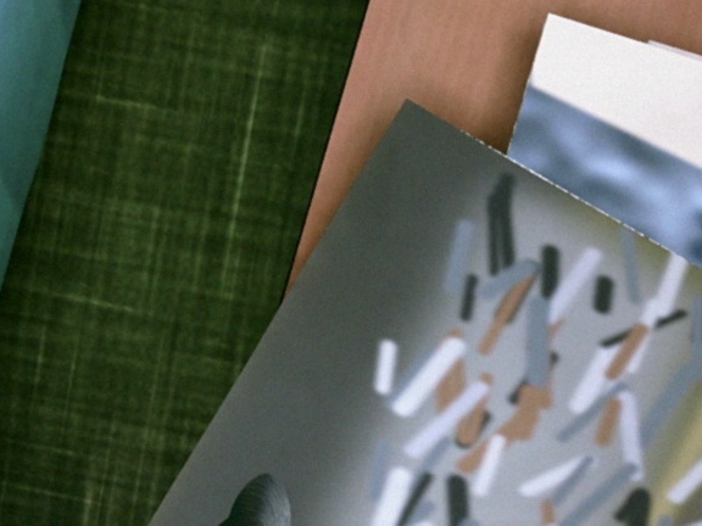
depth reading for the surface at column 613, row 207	9.3 inches
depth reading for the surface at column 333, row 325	9.3 inches
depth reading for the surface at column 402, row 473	9.4 inches
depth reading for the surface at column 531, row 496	9.3 inches
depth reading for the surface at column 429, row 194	9.2 inches
